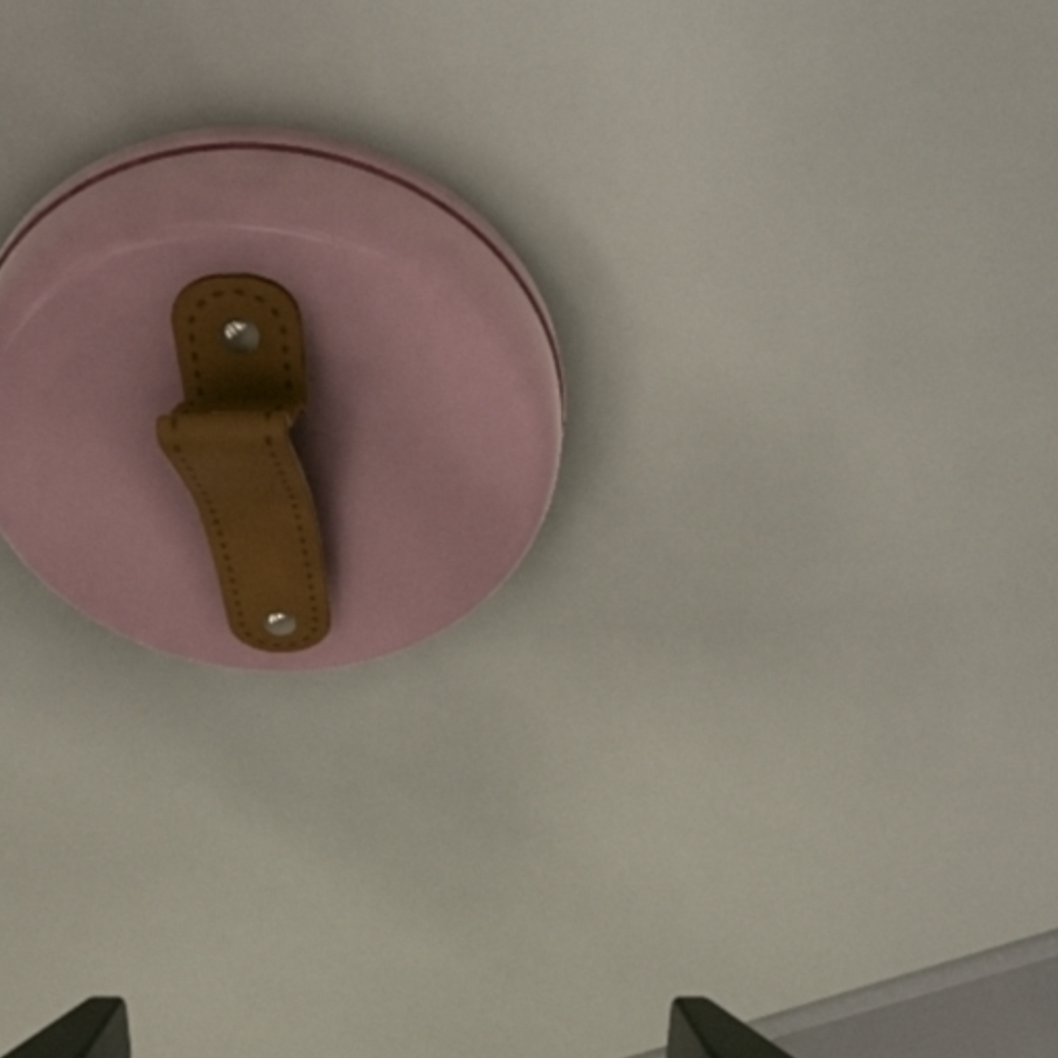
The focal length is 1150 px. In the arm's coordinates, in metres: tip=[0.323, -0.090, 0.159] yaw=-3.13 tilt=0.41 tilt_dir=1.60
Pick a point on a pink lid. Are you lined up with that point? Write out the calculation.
Pink lid: at (125, 385)
Going straight down, the gripper lands at: (395, 479)
Error right in the image: about -0.045 m
Error up in the image: about 0.021 m
Image right, in the arm's axes = (cos(yaw), sin(yaw)) = (cos(-3.13), sin(-3.13)) = (-1.000, -0.012)
Image up, in the arm's axes = (-sin(yaw), cos(yaw)) = (0.012, -1.000)
Move = error right * image right + error up * image up = -0.045 * (-1.000, -0.012) + 0.021 * (0.012, -1.000) = (0.045, -0.020) m
New position = tip + move = (0.323, -0.090) + (0.045, -0.020) = (0.368, -0.110) m
Length of the move = sqrt(0.045^2 + (-0.020)^2) = 0.049 m
Lined up (within 0.02 m)? 0.049 >= 0.02, so no
